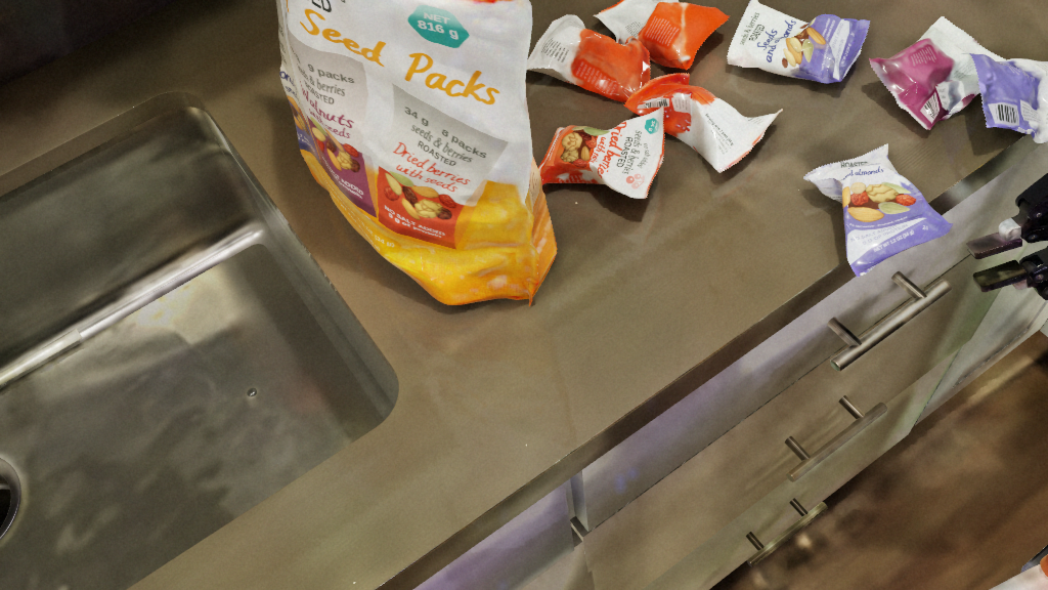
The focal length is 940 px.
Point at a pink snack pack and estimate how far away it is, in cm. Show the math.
Position in the image: (927, 81)
Edges: (920, 37), (967, 104)
Size in pixels = √((967 − 920)² + (104 − 37)²) = 82 px
Real size ≈ 6.5 cm
Distance = focal length × real size / size in pixels = 940 × 6.5 / 82 = 74.5 cm
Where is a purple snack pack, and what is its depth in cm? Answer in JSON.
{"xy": [897, 224], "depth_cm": 64.9}
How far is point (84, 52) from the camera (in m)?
0.872
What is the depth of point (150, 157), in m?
0.877
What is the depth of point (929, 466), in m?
1.522
